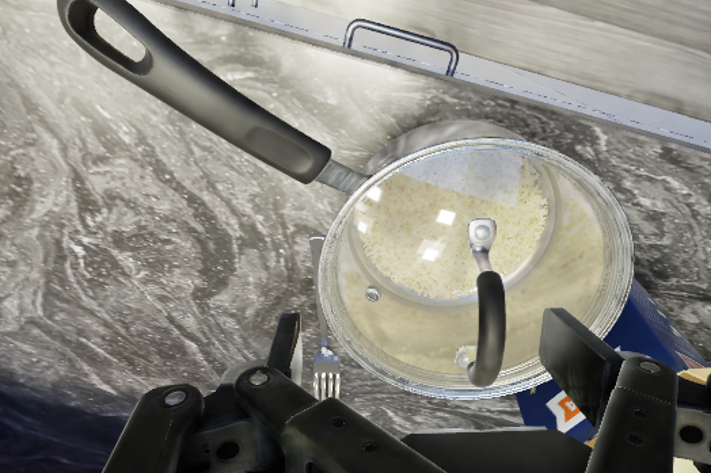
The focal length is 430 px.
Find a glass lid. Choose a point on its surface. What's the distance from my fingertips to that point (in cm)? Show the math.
Where the fingertips would meet: at (416, 316), depth: about 16.7 cm
Glass lid: at (471, 285), depth: about 23.1 cm
Ahead = object depth - fingertip depth = 23.1 - 16.7 = 6.4 cm
Right of the fingertips: about 3.8 cm
Down from the fingertips: about -0.3 cm
Straight-line distance = sqrt(ahead^2 + right^2 + down^2) = sqrt(6.4^2 + 3.8^2 + (-0.3)^2) = 7.4 cm
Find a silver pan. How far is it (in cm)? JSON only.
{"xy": [197, 83], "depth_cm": 18.5}
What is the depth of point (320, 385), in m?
0.43
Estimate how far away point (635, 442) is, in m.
0.08
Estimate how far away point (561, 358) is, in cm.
14.3
